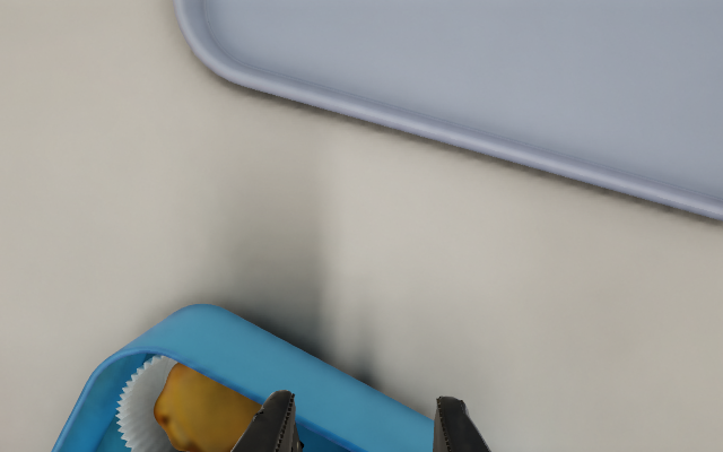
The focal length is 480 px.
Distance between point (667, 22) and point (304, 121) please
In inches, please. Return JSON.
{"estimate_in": 6.0}
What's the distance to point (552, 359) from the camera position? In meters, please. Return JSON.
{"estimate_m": 0.207}
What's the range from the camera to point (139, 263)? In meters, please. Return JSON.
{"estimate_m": 0.203}
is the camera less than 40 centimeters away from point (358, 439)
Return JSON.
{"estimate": true}
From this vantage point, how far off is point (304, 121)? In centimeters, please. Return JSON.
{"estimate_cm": 19.9}
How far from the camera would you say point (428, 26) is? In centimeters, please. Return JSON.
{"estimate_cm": 19.3}
